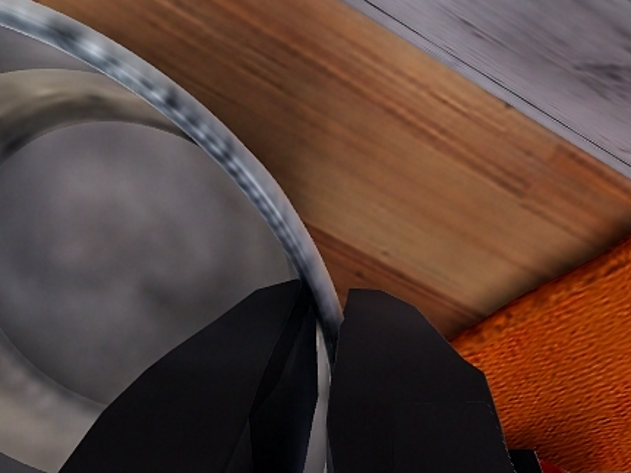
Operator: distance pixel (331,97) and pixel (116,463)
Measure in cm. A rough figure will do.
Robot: 8 centimeters
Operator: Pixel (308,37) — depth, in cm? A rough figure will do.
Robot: 9 centimeters
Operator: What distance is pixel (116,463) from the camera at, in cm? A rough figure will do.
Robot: 4 centimeters
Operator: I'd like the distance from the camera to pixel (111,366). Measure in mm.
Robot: 126 millimeters
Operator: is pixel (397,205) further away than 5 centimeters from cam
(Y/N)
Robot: Y
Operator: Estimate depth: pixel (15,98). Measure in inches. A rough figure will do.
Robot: 4 inches
